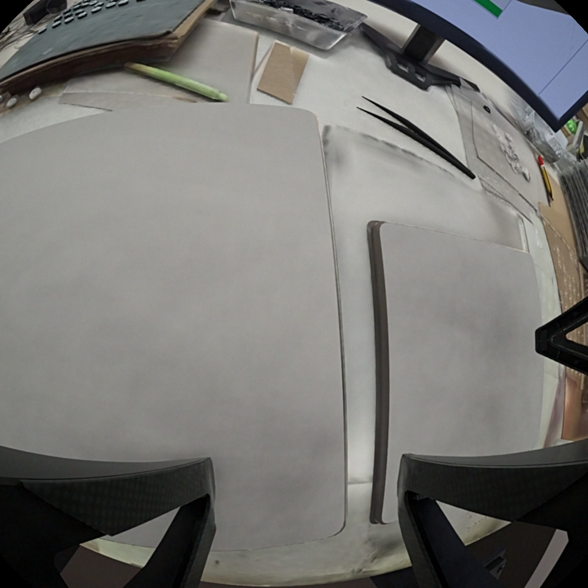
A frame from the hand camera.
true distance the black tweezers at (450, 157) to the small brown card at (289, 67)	177 millimeters
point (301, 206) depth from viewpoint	109 millimeters
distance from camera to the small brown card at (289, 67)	193 millimeters
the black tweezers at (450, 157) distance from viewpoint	210 millimeters
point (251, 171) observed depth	107 millimeters
